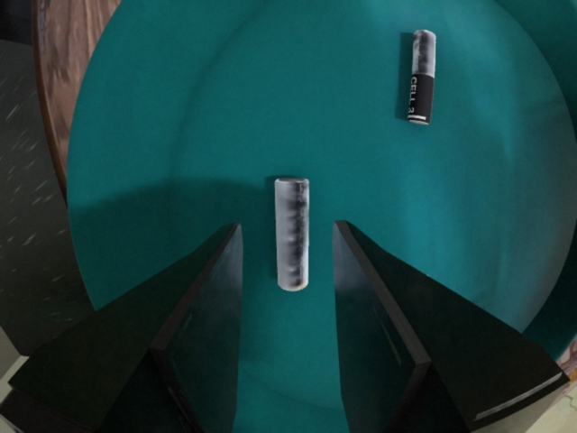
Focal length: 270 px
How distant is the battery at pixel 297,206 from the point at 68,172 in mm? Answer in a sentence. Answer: The battery at pixel 297,206 lies at a distance from the point at 68,172 of about 92 millimetres.
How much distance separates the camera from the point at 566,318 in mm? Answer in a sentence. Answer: As far as I can tell, the point at 566,318 is 121 millimetres from the camera.
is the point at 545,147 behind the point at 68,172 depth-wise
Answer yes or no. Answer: yes
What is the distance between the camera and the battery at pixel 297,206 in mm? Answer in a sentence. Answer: The battery at pixel 297,206 lies at roughly 106 millimetres from the camera.
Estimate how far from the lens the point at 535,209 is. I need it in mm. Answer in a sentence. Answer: Looking through the camera, the point at 535,209 is about 122 millimetres away.
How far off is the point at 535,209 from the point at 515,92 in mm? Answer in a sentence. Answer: The straight-line distance between the point at 515,92 and the point at 535,209 is 76 millimetres.
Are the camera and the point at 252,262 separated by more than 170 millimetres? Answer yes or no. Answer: no
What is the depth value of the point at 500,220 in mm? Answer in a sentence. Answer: Along the camera's viewing axis, the point at 500,220 is 123 millimetres out.
